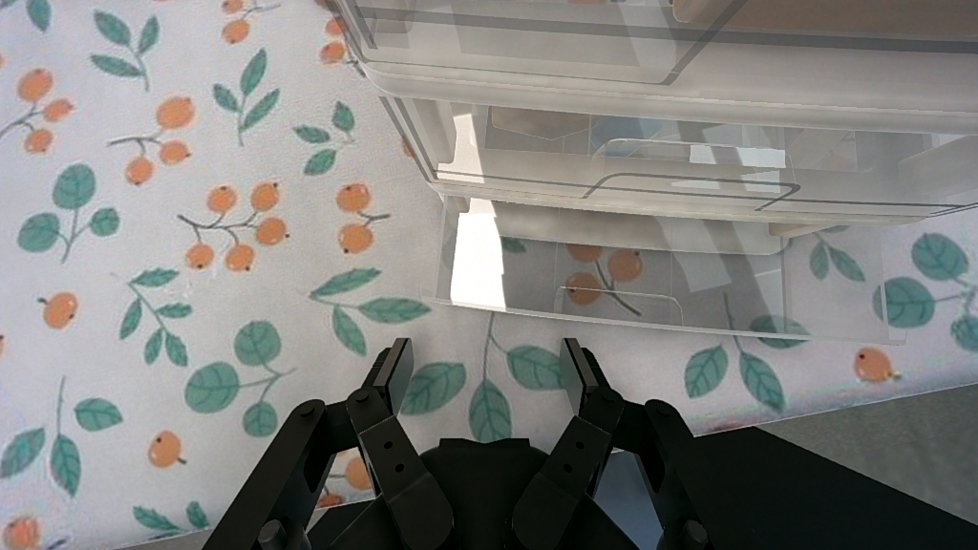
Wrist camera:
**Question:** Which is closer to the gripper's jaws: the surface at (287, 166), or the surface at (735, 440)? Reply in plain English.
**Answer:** It would be the surface at (287, 166).

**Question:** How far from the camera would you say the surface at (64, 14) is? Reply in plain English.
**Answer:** About 23.3 centimetres.

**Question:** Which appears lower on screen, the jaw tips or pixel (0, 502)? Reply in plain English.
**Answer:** Pixel (0, 502) is lower in the 2D image.

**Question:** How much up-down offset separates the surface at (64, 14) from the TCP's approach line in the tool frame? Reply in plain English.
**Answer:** Just 20.5 centimetres up.

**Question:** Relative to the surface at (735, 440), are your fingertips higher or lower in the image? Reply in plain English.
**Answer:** In the image, the fingertips appear higher than the surface at (735, 440).

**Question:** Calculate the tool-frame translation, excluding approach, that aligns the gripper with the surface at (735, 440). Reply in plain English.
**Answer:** It's 33.0 centimetres to the right and 25.1 centimetres down in the gripper's frame.

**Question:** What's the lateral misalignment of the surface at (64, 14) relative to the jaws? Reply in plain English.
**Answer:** Roughly 34.5 centimetres to the left.

